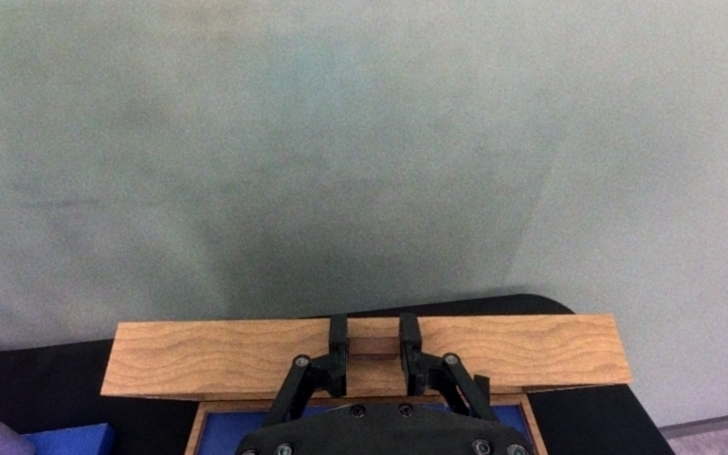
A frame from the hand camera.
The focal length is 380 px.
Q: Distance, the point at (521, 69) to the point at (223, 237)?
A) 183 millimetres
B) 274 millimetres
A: B
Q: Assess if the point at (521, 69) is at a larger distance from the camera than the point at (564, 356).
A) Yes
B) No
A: A
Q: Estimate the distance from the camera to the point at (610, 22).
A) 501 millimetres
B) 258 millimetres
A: B
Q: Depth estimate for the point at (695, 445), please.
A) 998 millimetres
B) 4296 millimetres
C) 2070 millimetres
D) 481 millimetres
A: A
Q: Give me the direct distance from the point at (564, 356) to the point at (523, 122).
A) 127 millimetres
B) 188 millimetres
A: B
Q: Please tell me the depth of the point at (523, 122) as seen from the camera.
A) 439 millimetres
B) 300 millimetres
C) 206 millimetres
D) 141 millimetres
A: B
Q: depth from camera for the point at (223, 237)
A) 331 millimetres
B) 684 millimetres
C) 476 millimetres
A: A
